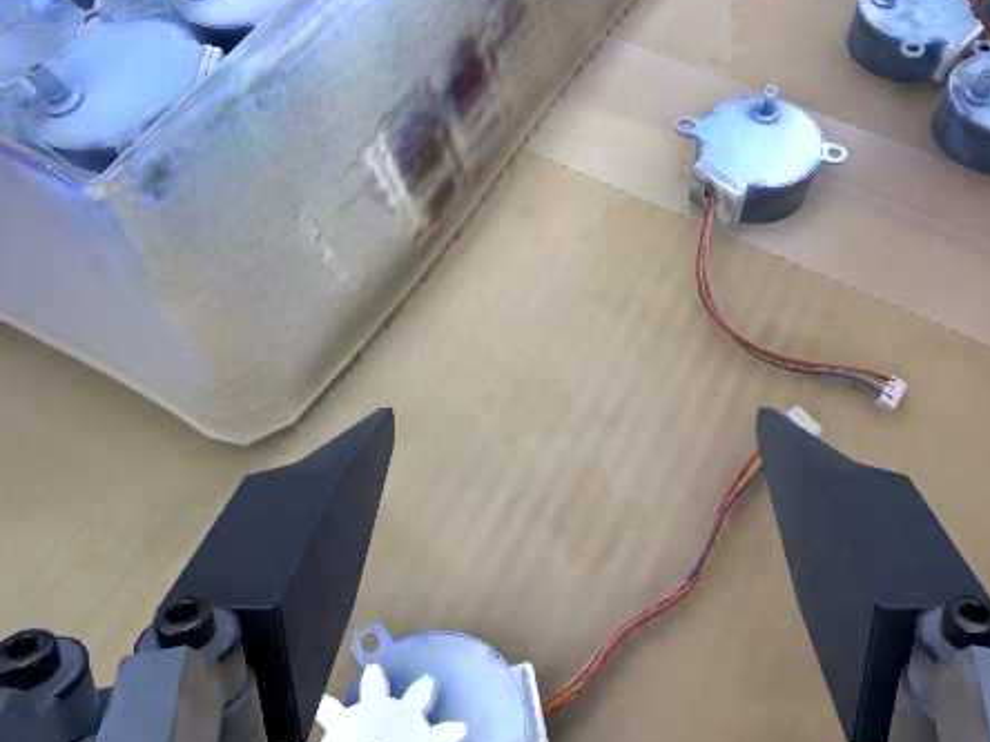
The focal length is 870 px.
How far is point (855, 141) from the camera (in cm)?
27.7
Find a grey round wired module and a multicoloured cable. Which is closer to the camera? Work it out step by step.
Grey round wired module: pixel (772, 168), depth ≈ 24.8 cm
Multicoloured cable: pixel (754, 462), depth ≈ 21.2 cm
Depths: 21.2 < 24.8
Answer: multicoloured cable
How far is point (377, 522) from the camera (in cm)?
20.9
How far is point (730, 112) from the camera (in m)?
0.260
